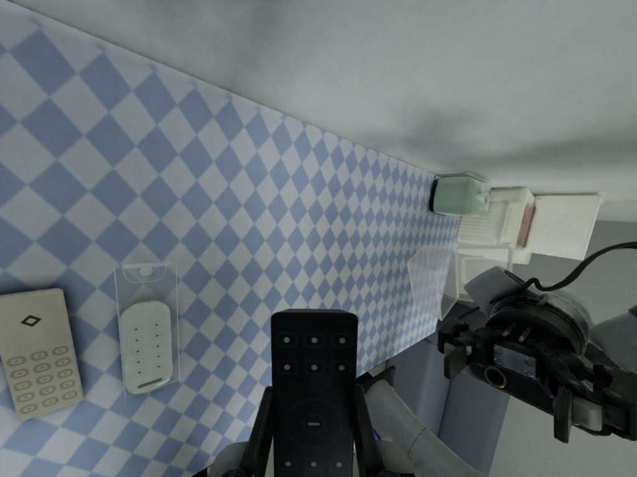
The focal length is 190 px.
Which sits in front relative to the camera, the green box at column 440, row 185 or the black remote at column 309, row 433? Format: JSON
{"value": "black remote"}

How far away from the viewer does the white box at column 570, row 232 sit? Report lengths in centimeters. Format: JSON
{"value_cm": 61.8}

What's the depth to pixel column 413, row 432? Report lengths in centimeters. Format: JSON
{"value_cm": 46.3}

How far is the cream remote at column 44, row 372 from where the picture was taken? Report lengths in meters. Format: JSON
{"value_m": 0.195}

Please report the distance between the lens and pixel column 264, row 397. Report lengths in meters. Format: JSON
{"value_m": 0.101}

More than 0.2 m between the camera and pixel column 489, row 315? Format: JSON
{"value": true}

